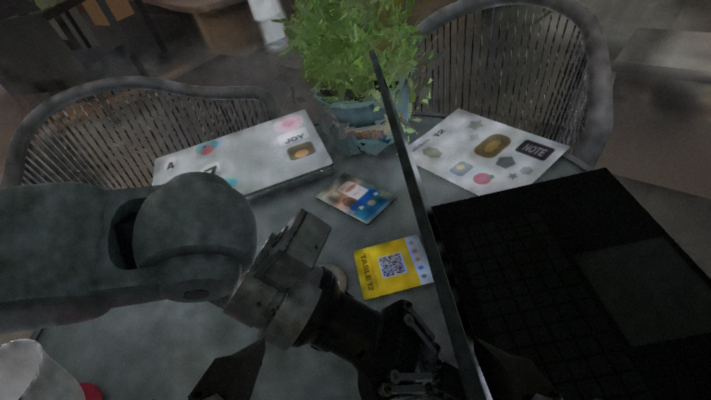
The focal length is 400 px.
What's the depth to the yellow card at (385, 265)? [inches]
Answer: 20.3
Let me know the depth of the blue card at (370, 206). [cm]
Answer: 60.0
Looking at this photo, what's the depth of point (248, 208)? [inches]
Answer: 12.9
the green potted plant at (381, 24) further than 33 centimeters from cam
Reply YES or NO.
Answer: YES
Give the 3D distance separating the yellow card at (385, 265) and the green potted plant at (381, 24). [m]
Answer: 0.350
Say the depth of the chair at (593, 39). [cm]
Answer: 85.4
